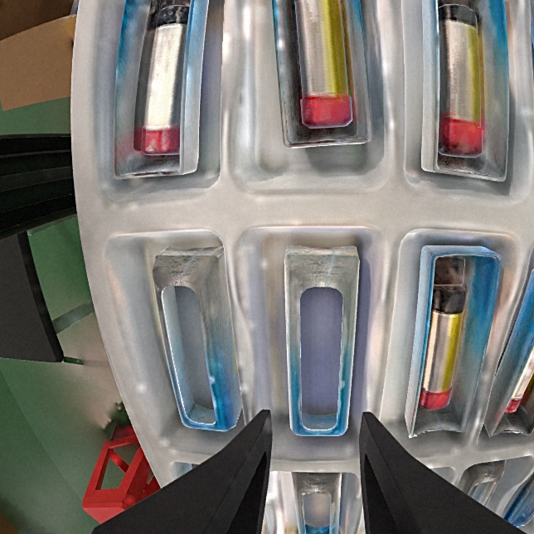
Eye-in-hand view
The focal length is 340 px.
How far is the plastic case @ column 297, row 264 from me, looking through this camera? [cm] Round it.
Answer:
Depth: 11 centimetres.
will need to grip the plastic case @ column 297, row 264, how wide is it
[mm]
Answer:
24 millimetres, roughly.
